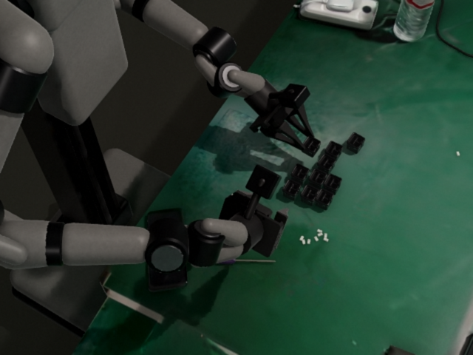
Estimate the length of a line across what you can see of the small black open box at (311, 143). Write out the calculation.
True size ≈ 3.6 cm
Edges: (306, 154), (315, 138)
Size in the image = √((315 - 306)² + (154 - 138)²) = 18 px
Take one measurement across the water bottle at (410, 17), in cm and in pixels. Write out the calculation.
True size ≈ 6.5 cm
Edges: (397, 14), (427, 22)
Size in the image = √((427 - 397)² + (22 - 14)²) = 31 px
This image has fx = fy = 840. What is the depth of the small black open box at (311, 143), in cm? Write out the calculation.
Depth = focal length × true size / size in the image = 840 × 3.6 / 18 = 168.0 cm
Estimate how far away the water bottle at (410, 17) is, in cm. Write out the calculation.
Depth = focal length × true size / size in the image = 840 × 6.5 / 31 = 176.1 cm
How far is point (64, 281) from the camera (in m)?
2.115
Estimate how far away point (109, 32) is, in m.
1.416
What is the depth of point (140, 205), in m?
2.214
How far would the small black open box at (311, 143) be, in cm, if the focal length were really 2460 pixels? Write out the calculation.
Depth = focal length × true size / size in the image = 2460 × 3.6 / 18 = 492.0 cm
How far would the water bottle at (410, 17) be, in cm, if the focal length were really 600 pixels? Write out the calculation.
Depth = focal length × true size / size in the image = 600 × 6.5 / 31 = 125.8 cm
